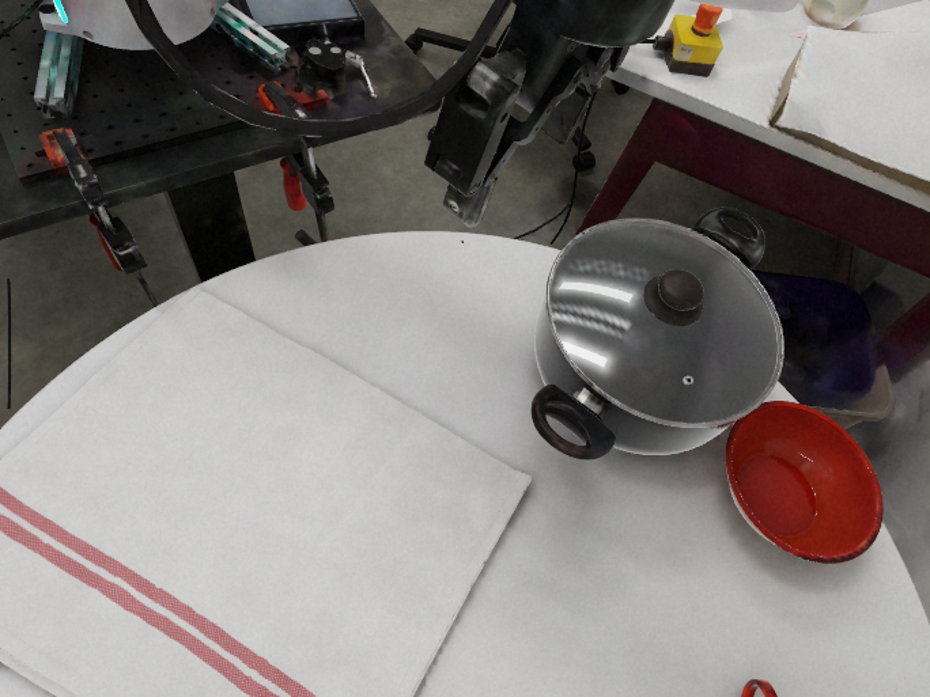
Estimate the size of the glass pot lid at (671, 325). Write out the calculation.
Real span ≈ 24.4 cm
Opposite edges: (552, 266), (777, 378)
Apparent span = sqrt((777 - 552)^2 + (378 - 266)^2) = 251 px
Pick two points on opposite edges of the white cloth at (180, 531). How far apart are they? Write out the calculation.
Real span ≈ 40.2 cm
Opposite edges: (23, 440), (425, 672)
Apparent span = sqrt((425 - 23)^2 + (672 - 440)^2) = 464 px
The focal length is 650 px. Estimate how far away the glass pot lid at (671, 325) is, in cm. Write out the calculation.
Depth = focal length * real span / apparent span = 650 * 24.4 / 251 = 63.2 cm
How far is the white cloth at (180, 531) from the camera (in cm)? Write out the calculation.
Depth = focal length * real span / apparent span = 650 * 40.2 / 464 = 56.3 cm
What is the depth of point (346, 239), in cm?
76.1
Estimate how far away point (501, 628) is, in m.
0.558
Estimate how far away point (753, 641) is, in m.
0.590
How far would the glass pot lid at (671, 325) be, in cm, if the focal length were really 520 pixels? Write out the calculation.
Depth = focal length * real span / apparent span = 520 * 24.4 / 251 = 50.5 cm
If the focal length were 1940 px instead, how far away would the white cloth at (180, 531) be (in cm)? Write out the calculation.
Depth = focal length * real span / apparent span = 1940 * 40.2 / 464 = 168.1 cm
